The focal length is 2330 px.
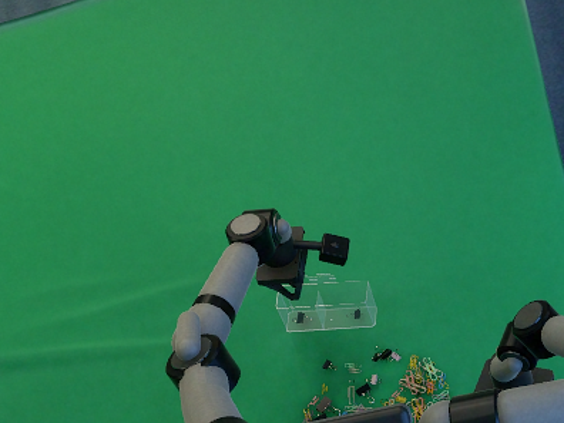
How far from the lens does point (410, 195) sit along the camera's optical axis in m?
3.825

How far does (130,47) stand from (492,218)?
0.827 meters

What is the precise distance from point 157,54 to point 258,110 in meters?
0.260

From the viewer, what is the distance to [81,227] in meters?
3.963

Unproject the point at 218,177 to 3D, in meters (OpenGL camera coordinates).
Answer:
(-0.108, 0.058, -3.958)

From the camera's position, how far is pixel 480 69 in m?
3.968

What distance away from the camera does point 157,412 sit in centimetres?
366.9

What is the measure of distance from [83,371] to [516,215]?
2.427 ft

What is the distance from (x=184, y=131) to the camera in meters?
4.047

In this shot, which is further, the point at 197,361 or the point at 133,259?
the point at 133,259

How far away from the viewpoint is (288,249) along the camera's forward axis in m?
3.549

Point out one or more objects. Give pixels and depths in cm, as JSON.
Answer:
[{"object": "clear plastic organizer", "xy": [351, 304], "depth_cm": 362.4}]

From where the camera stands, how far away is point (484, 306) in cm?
364.2

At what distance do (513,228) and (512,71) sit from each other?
342mm

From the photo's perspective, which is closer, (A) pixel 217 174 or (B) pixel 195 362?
(B) pixel 195 362

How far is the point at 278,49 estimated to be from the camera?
412.0 centimetres

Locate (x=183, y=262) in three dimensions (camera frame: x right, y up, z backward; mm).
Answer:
(-164, -85, -3855)

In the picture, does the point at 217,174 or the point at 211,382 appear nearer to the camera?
the point at 211,382
